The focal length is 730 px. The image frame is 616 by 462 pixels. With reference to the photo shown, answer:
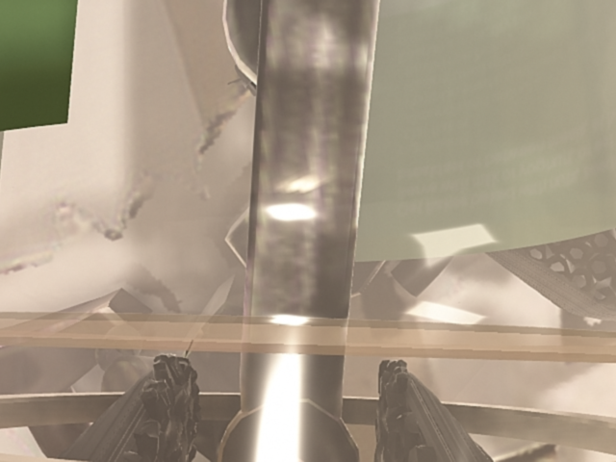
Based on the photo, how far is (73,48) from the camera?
0.136ft

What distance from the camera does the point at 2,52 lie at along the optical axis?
43mm

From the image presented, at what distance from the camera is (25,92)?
42mm

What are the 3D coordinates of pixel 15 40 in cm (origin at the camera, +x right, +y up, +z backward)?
(-1.7, 1.1, -4.3)

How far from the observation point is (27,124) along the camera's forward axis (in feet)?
0.136

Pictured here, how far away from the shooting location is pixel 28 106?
0.042 meters

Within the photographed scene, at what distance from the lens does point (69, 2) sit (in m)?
0.042

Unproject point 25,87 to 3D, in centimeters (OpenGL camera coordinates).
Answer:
(-1.6, 0.8, -4.2)

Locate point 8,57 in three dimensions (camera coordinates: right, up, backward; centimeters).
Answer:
(-1.8, 1.0, -4.3)

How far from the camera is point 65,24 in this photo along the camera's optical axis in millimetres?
42

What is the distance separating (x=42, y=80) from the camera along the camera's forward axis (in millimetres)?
42

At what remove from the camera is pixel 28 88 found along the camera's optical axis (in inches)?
1.65
